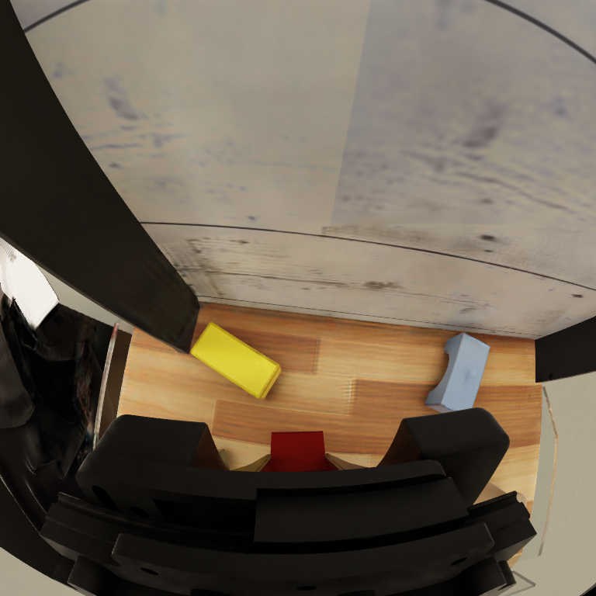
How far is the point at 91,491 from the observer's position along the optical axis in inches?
1.36

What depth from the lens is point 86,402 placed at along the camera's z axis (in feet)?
1.014

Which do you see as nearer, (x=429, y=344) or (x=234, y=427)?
(x=234, y=427)

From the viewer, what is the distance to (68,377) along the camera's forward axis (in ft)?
0.925

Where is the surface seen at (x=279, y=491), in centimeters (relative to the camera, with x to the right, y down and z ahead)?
(-0.3, 2.7, 3.5)

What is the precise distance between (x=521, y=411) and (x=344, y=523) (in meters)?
0.286

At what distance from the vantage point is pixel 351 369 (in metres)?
0.230

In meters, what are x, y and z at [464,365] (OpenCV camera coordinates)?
(0.127, 0.051, 0.202)

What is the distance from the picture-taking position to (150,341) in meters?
0.234

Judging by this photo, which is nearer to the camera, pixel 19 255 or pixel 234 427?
pixel 234 427

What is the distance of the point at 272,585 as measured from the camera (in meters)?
0.023

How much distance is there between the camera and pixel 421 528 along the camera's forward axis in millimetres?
29

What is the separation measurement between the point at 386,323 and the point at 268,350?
99mm

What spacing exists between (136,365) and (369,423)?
19.8 cm

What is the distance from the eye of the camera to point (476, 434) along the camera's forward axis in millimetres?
43

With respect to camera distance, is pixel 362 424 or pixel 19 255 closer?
pixel 362 424

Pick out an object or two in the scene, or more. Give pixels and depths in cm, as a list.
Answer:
- yellow block (249, 377): 19.7 cm
- bridge block (470, 358): 20.4 cm
